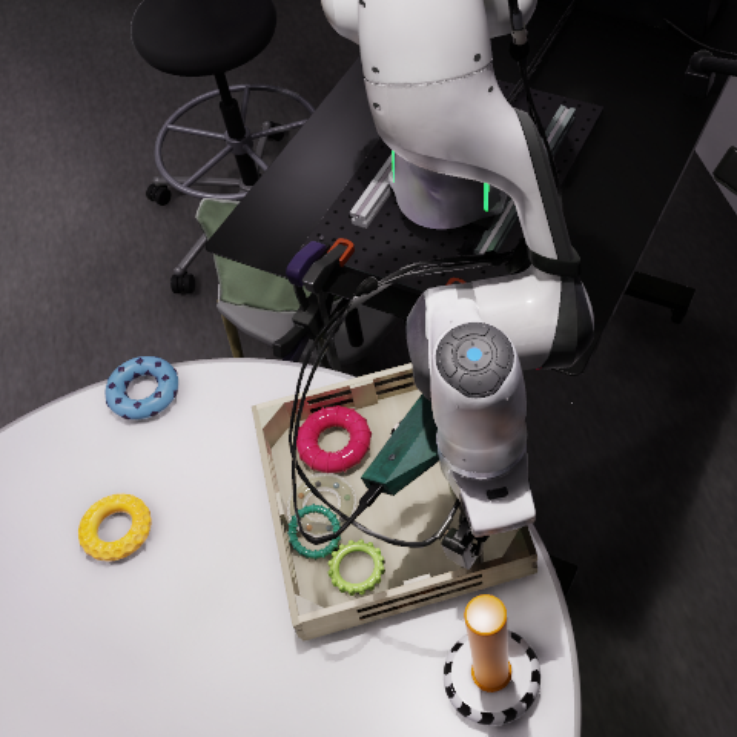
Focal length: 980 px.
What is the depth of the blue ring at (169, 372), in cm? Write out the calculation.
Physical size ~ 9.3 cm
Opposite edges: (106, 387), (177, 387)
Size in the image = 177 - 106 = 71 px
Distance = focal length * physical size / size in the image = 980 * 9.3 / 71 = 128.4 cm
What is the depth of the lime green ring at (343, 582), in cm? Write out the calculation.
Physical size ~ 6.7 cm
Opposite edges: (330, 578), (383, 555)
Size in the image = sqrt((383 - 330)**2 + (578 - 555)**2) = 58 px
Distance = focal length * physical size / size in the image = 980 * 6.7 / 58 = 113.2 cm
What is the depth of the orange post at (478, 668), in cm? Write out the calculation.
Physical size ~ 10.2 cm
Opposite edges: (445, 691), (524, 639)
Size in the image = sqrt((524 - 445)**2 + (691 - 639)**2) = 95 px
Distance = focal length * physical size / size in the image = 980 * 10.2 / 95 = 105.2 cm
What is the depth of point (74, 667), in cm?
111.1
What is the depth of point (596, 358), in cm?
261.9
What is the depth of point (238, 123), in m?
2.67
